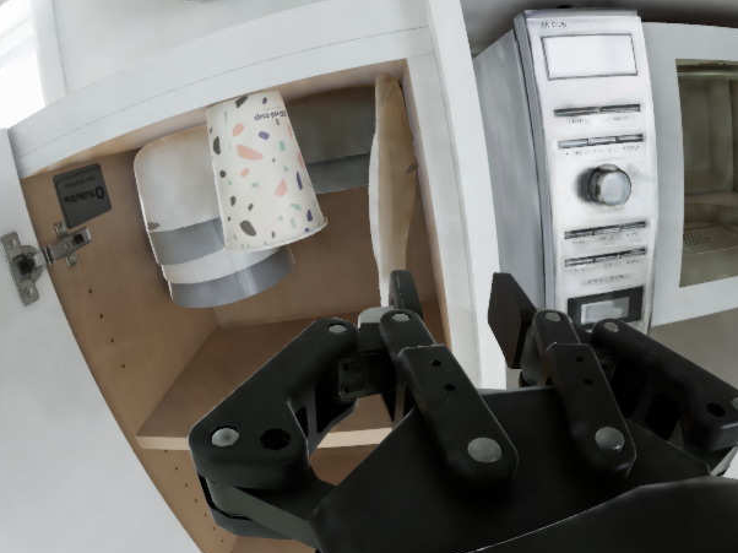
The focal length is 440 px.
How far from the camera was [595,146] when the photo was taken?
0.257 metres

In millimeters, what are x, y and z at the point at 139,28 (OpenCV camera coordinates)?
(-374, -405, 563)

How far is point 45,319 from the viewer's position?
12.71 inches

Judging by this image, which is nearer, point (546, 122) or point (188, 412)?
point (546, 122)

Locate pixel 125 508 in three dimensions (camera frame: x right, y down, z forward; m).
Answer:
(-0.262, 0.252, 0.375)

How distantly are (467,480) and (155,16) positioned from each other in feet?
2.483

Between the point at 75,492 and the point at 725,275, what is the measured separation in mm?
651

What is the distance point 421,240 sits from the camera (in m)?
0.614

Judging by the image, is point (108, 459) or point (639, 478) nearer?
point (639, 478)

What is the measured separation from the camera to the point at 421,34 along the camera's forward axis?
251mm

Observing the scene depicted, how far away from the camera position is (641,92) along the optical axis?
0.238m

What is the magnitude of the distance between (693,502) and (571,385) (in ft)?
0.173

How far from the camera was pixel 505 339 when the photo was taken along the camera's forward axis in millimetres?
147

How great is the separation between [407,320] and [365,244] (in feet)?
1.662

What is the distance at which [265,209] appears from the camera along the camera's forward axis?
30.3 cm

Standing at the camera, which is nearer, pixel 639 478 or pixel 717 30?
pixel 639 478

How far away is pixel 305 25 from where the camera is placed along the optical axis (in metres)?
0.253
